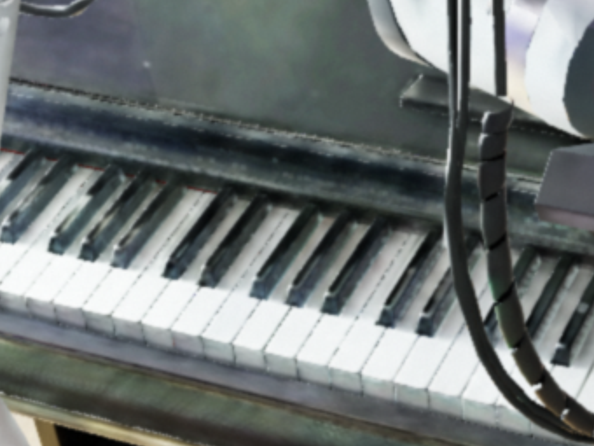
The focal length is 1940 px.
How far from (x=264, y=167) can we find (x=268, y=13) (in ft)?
0.365

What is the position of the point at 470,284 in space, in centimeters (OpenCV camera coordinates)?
(7.6, 2.7, 84.6)

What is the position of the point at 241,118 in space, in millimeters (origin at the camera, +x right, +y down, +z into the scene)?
(-39, -75, 1386)

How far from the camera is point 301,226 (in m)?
1.383

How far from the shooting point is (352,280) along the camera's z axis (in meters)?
1.336

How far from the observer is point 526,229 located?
1335mm

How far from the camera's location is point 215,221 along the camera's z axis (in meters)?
1.409

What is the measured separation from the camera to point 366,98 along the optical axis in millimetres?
1351

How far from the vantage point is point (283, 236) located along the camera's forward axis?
1.375m

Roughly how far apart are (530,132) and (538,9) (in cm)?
34.3

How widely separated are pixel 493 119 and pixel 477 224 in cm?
56.3

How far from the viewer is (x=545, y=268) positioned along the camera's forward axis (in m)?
1.336

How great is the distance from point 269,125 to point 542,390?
53.9 centimetres

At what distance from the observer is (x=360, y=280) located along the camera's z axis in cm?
135.0

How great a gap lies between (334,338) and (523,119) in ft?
0.633

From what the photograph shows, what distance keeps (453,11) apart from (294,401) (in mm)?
545

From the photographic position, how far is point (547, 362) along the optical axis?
1.261 metres

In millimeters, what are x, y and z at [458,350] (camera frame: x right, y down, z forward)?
(107, 84, 1280)
